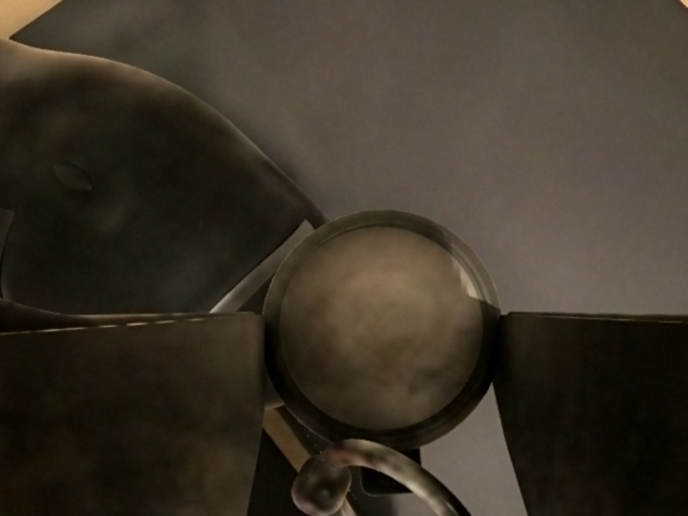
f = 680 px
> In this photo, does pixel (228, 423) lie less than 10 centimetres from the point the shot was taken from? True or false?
true
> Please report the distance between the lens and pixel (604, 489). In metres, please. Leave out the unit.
0.062
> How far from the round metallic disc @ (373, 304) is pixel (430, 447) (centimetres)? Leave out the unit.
7.7
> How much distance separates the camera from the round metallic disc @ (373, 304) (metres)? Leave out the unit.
0.097
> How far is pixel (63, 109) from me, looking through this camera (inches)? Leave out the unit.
5.5
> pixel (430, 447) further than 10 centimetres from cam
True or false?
true
